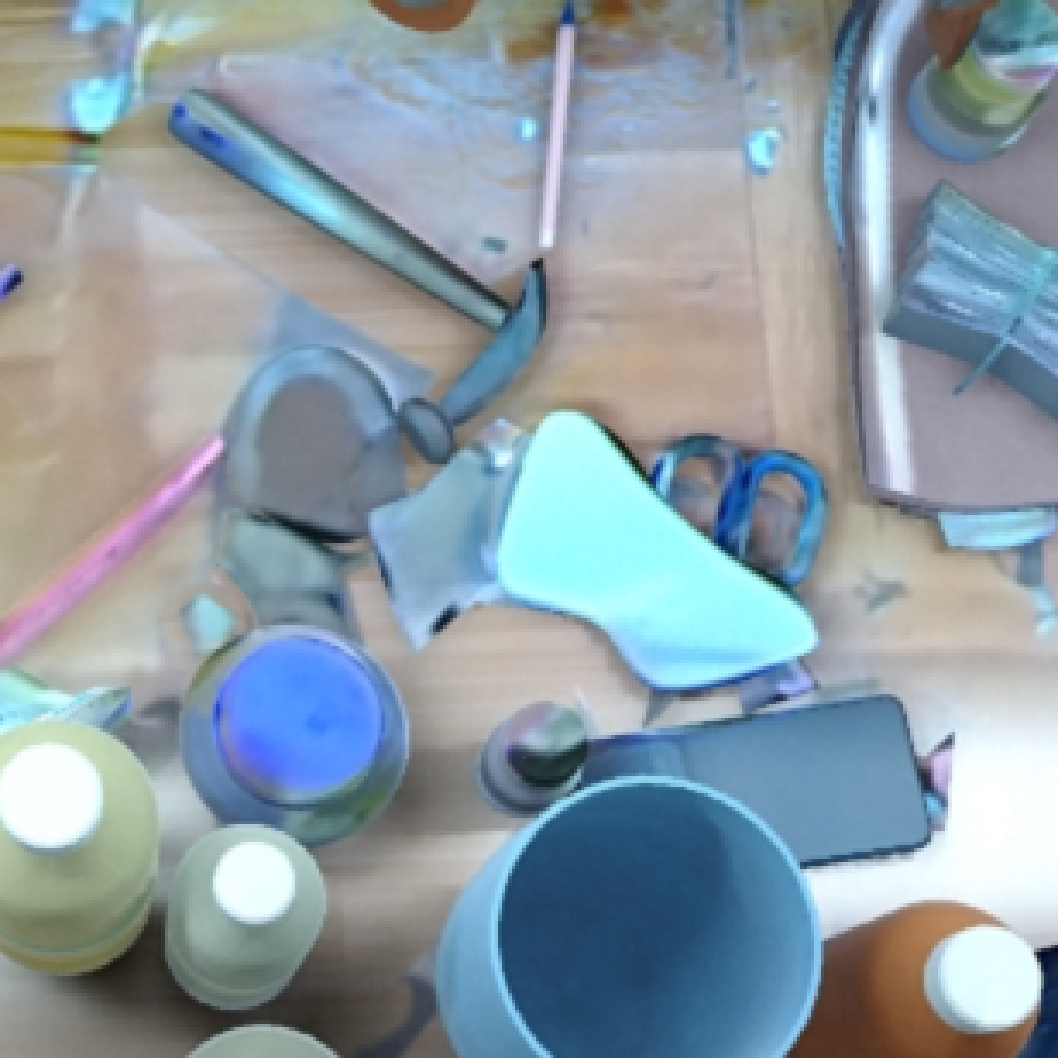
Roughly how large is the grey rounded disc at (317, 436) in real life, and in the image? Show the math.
Physical size ≈ 10.1 cm
Edges: (317, 343), (317, 541)
Apparent size = 541 − 343 = 198 px
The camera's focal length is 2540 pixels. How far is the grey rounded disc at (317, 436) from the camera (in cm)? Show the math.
Depth = focal length × physical size / apparent size = 2540 × 10.1 / 198 = 129.6 cm
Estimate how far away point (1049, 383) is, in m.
1.215
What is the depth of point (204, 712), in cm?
114.7
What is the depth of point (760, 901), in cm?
104.6
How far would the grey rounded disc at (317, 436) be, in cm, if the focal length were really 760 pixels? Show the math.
Depth = focal length × physical size / apparent size = 760 × 10.1 / 198 = 38.8 cm
